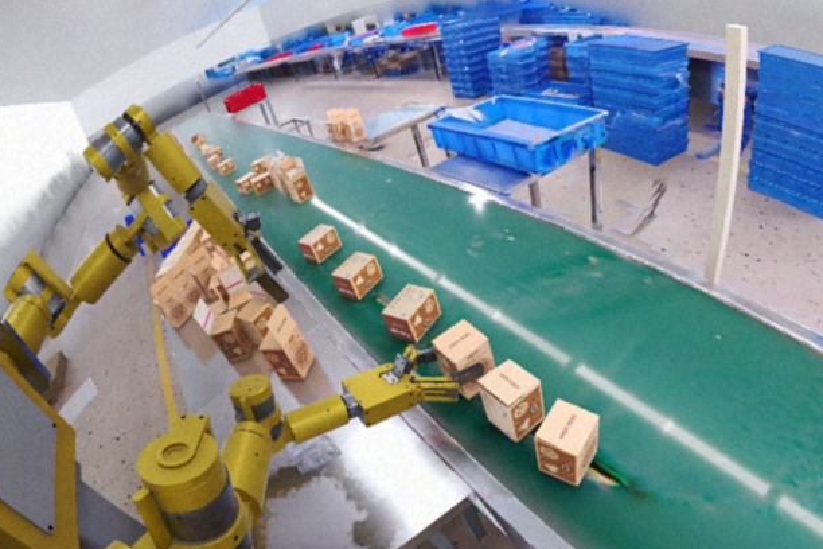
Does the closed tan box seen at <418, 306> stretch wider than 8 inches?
no
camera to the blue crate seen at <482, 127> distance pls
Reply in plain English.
The z-distance from the camera to the blue crate seen at <482, 127> is 73.7 inches.
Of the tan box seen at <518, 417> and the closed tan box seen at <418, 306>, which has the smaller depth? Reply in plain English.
Out of the tan box seen at <518, 417> and the closed tan box seen at <418, 306>, closest to the camera is the tan box.
